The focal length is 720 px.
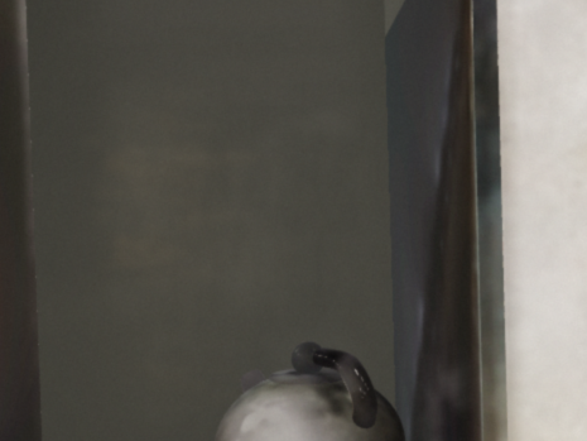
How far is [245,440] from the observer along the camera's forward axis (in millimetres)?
438

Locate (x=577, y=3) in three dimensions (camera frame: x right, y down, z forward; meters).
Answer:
(0.132, -0.101, 0.330)

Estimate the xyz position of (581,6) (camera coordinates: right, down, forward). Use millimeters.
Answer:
(134, -99, 330)

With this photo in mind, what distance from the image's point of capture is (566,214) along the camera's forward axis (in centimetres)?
32.9

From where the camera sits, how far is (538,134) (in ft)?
1.082

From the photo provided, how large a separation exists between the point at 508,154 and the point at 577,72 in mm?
51

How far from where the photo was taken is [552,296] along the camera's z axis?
12.95 inches

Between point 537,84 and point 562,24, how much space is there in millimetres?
30

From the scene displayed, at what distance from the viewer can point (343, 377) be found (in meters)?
0.442

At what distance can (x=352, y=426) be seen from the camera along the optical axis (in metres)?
0.433

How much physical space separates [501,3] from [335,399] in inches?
9.86

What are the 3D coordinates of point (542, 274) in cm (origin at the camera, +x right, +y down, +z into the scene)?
(11.6, 2.5, 32.9)

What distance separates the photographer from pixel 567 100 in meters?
0.330

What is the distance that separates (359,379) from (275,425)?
57 millimetres

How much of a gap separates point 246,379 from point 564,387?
10.08 inches

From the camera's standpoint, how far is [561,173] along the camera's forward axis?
1.081ft

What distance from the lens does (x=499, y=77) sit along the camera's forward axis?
1.083 feet
